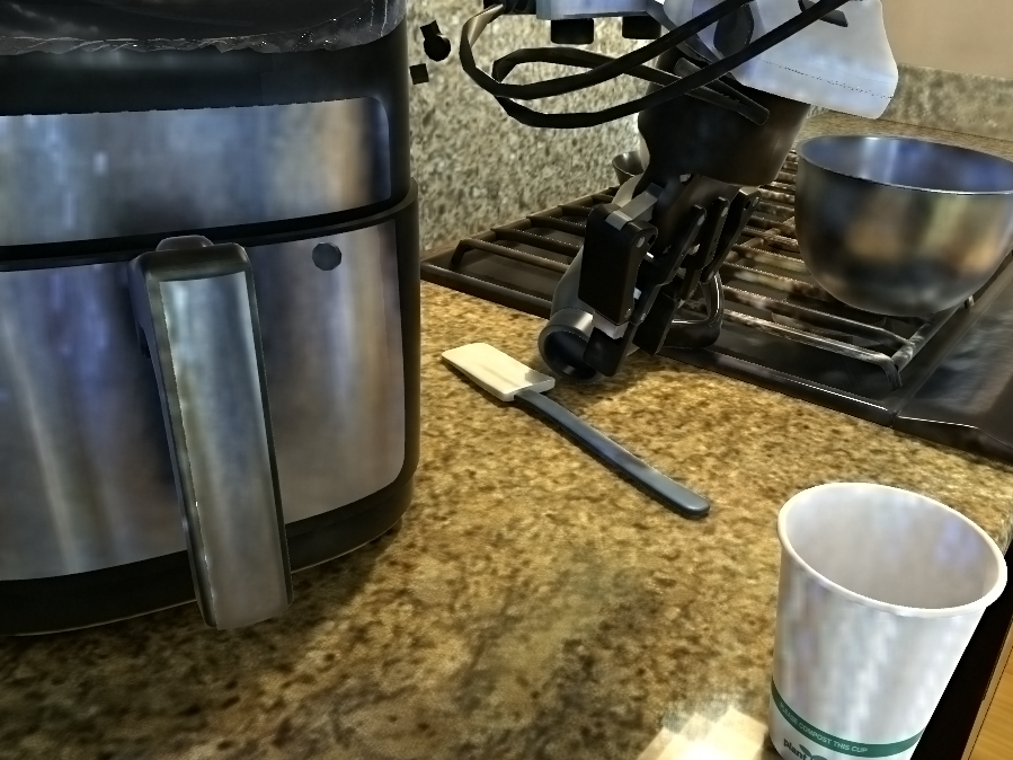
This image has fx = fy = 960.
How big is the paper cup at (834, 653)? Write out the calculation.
Real size ≈ 12.8 cm
Endpoints: (779, 754), (921, 496)
Size in the image = √((921 − 779)² + (754 − 496)²) = 294 px
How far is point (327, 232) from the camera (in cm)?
41.2
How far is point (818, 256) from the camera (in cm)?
80.1
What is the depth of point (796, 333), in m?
0.78
